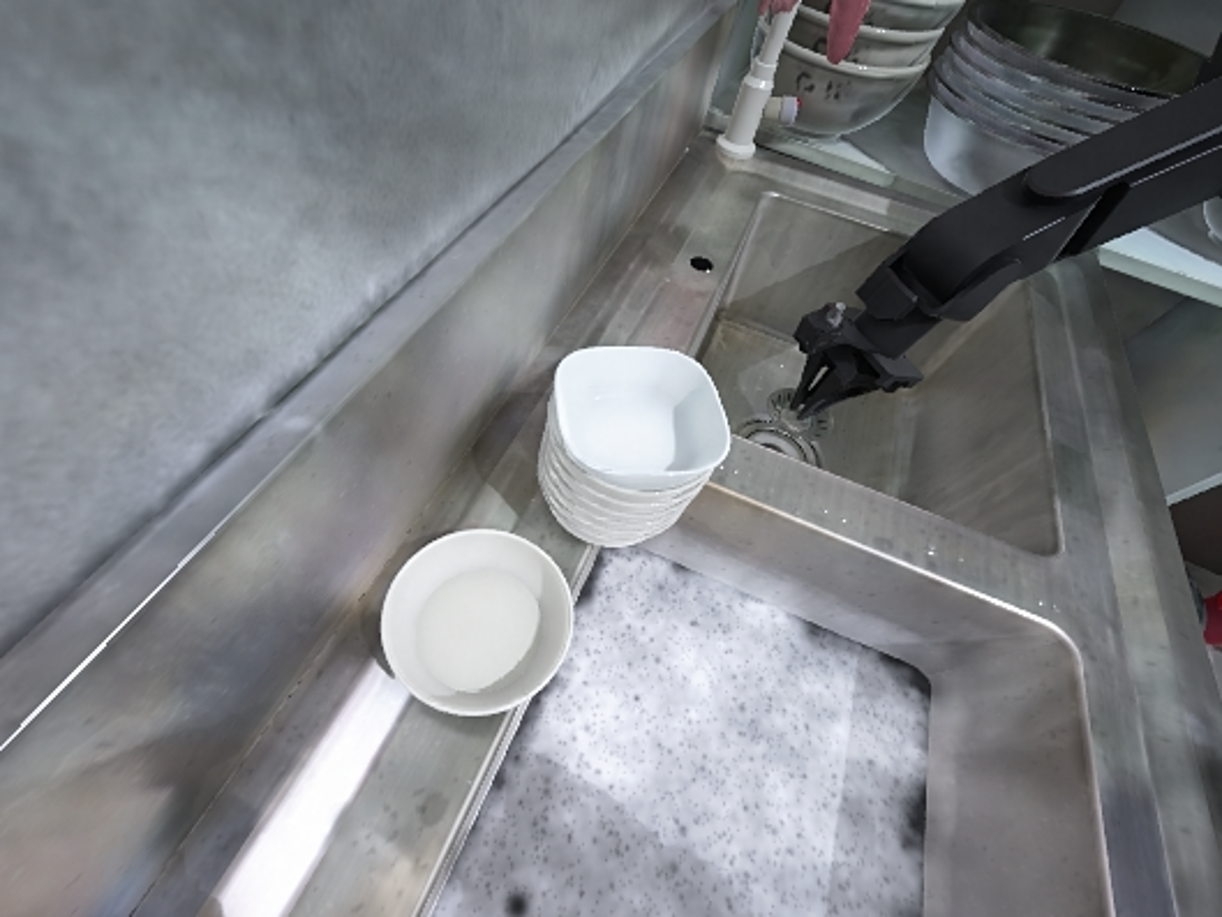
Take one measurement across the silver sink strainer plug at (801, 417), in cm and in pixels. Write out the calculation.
Actual span ≈ 7.8 cm
Opposite edges: (769, 397), (829, 435)
Apparent span = √((829 − 769)² + (435 − 397)²) = 71 px
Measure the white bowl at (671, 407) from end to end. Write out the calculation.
Actual span ≈ 8.6 cm
Opposite edges: (557, 418), (724, 418)
Apparent span = 724 − 557 = 167 px
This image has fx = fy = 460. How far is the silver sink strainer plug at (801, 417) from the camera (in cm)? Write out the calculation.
Depth = focal length × actual span / apparent span = 460 × 7.8 / 71 = 50.5 cm
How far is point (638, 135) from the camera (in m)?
0.366
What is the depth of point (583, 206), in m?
0.319
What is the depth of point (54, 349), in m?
0.108
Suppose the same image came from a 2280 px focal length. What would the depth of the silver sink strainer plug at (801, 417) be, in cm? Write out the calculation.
Depth = focal length × actual span / apparent span = 2280 × 7.8 / 71 = 250.5 cm
